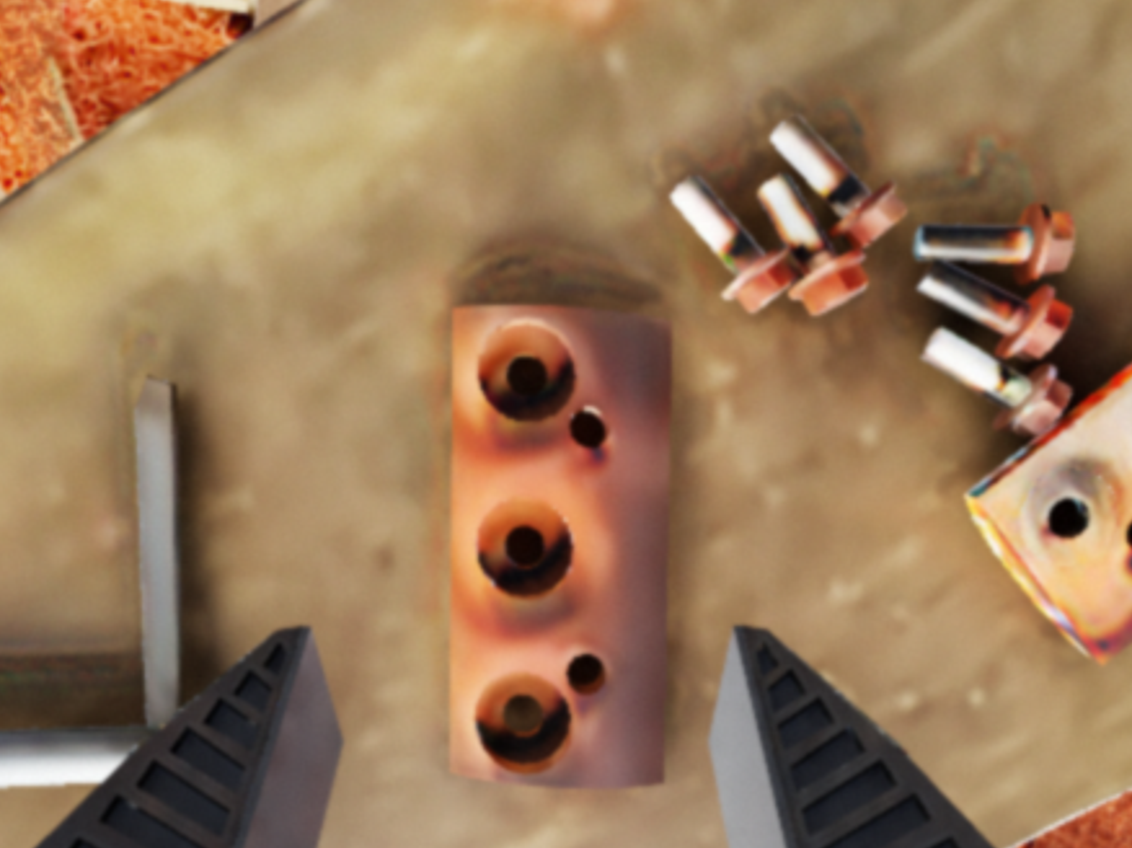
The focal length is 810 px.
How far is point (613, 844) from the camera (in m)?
0.134
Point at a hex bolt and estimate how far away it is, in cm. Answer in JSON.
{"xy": [1045, 244], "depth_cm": 11.9}
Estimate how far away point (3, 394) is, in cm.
13.4
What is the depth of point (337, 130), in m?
0.131
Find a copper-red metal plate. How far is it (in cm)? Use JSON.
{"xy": [621, 585], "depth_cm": 12.6}
